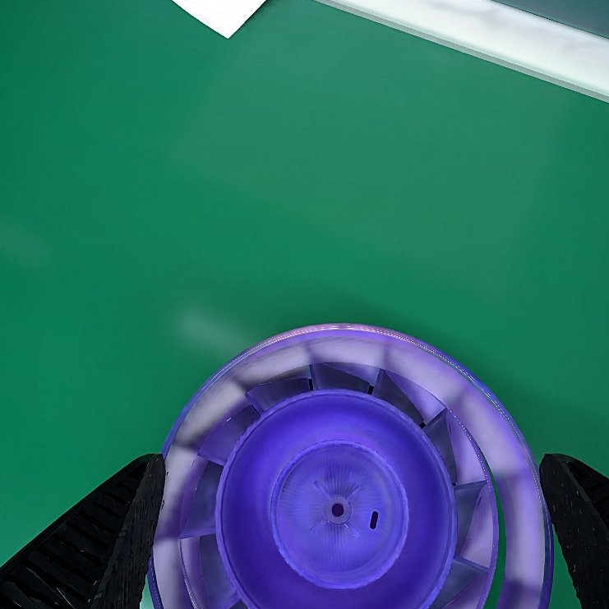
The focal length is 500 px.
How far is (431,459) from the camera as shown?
20.8 centimetres

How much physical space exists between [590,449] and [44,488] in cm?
27.0

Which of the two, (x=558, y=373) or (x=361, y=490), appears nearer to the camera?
(x=361, y=490)

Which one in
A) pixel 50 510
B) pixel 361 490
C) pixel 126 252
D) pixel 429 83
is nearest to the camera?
pixel 361 490

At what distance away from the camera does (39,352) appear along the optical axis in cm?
26.7

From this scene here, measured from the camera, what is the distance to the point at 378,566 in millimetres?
178

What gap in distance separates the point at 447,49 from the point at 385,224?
0.470ft

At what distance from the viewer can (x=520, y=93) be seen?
0.329 metres

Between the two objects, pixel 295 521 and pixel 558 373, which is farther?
pixel 558 373

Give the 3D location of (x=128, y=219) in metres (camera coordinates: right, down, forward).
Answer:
(-0.104, -0.050, 0.295)

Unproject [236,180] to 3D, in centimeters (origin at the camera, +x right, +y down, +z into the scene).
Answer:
(-4.1, -7.5, 30.5)

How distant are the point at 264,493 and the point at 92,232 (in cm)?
18.3

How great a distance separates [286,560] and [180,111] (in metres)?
0.269

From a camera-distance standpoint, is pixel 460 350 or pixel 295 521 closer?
pixel 295 521

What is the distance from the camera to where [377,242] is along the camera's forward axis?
0.291 metres

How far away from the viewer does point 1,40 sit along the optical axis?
13.45 inches

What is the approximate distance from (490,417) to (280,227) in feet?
0.555

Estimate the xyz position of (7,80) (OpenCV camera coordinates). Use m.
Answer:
(-0.195, -0.147, 0.330)

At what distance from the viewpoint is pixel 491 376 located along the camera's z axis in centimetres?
26.5

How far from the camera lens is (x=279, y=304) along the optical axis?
27.8cm

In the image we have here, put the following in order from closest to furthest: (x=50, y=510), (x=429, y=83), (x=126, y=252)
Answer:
(x=50, y=510) < (x=126, y=252) < (x=429, y=83)

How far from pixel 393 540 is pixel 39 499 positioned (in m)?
0.170

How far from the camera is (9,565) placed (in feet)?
0.309
